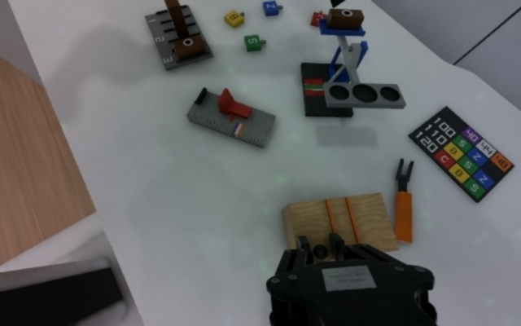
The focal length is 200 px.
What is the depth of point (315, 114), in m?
0.296
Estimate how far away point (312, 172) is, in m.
0.273
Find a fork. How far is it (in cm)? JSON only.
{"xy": [406, 231], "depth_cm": 23.9}
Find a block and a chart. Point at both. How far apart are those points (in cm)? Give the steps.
Block: at (348, 20), depth: about 27.1 cm
Chart: at (443, 137), depth: about 29.6 cm
Gap across the image: about 21.3 cm
Depth gap = 29.6 - 27.1 = 2.5 cm
Total distance = sqrt(gap across the image^2 + depth gap^2) = sqrt(21.3^2 + 2.5^2) = 21.4 cm
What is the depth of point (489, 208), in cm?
26.8
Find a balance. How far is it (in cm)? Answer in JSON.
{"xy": [321, 94], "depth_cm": 30.7}
